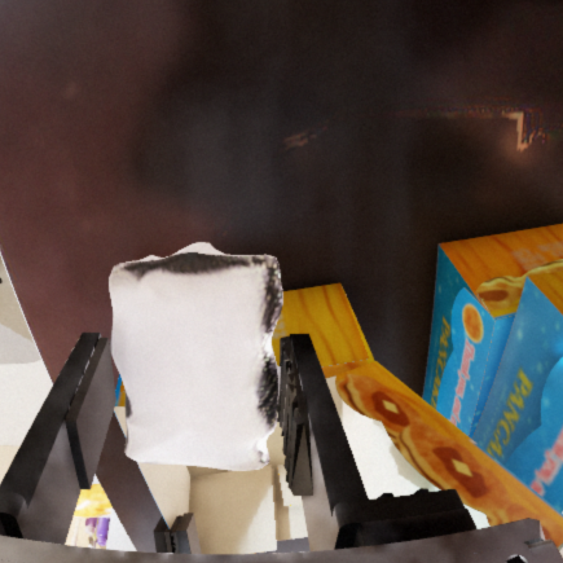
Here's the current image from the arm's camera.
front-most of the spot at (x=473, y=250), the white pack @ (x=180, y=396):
The white pack @ (x=180, y=396)
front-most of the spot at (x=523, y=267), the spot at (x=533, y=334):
The spot at (x=533, y=334)
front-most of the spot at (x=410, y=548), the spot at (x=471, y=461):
The spot at (x=410, y=548)
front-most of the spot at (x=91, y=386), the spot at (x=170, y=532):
The spot at (x=91, y=386)
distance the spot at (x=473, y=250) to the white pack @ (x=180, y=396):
17 cm
